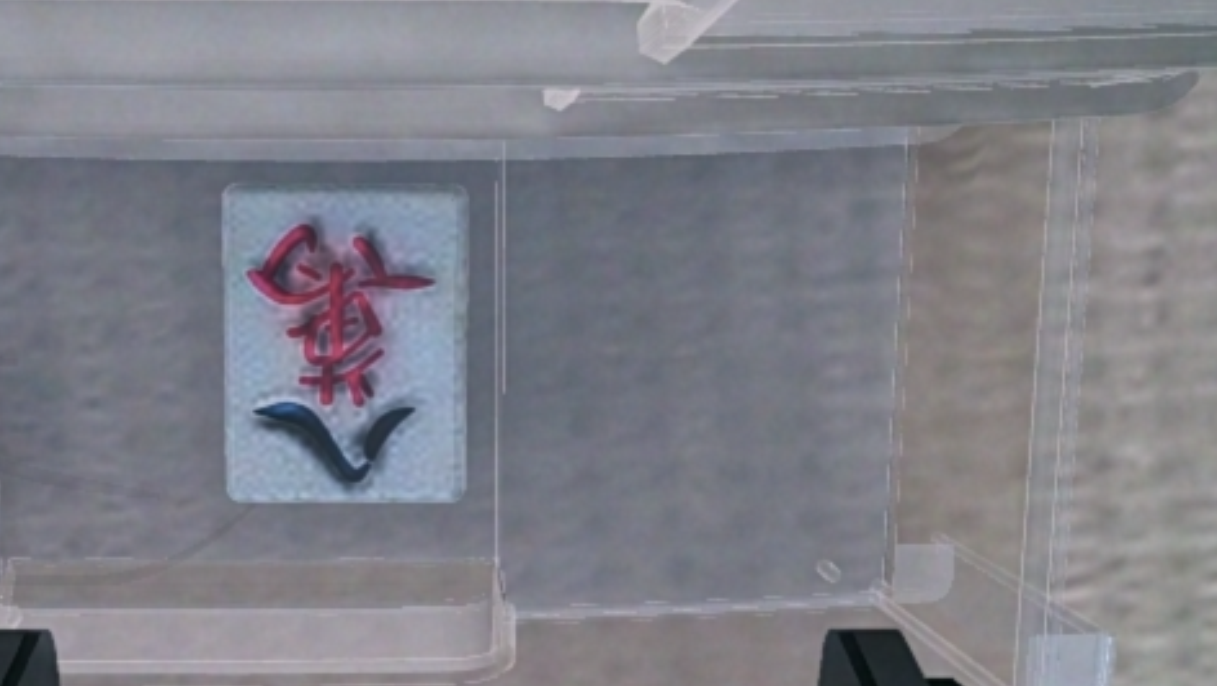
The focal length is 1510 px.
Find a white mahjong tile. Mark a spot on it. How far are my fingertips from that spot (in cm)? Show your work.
Where the fingertips would meet: at (439, 677), depth: about 16.6 cm
White mahjong tile: at (367, 346), depth: about 19.8 cm
Ahead = object depth - fingertip depth = 19.8 - 16.6 = 3.2 cm
Right of the fingertips: about -0.9 cm
Down from the fingertips: about -3.8 cm
Total distance = sqrt(ahead^2 + right^2 + down^2) = sqrt(3.2^2 + (-0.9)^2 + (-3.8)^2) = 5.0 cm
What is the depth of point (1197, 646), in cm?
24.2
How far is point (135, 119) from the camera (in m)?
0.159
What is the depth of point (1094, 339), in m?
0.234
